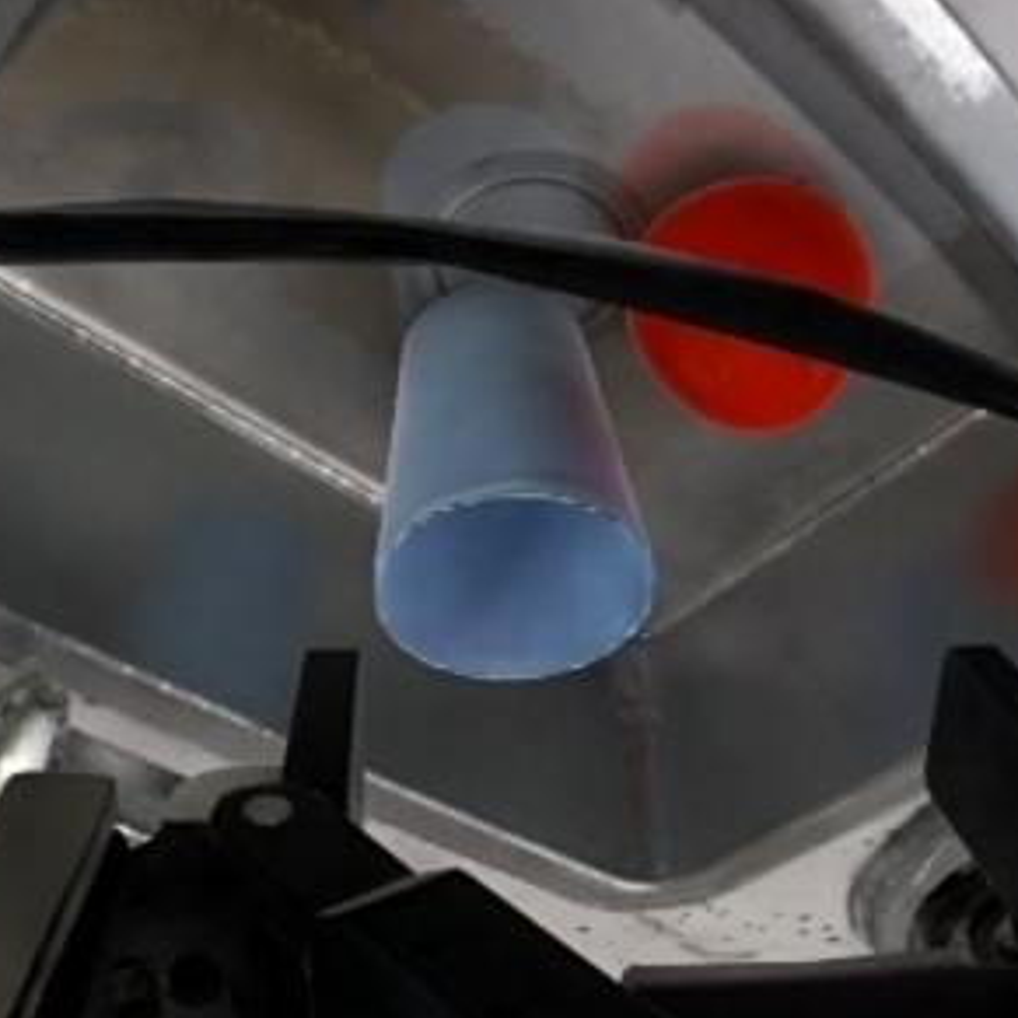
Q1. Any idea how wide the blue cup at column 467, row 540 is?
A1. 4.4 centimeters

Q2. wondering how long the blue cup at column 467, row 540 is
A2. 7.4 centimeters

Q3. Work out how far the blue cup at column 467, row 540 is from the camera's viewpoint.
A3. 25.5 centimeters

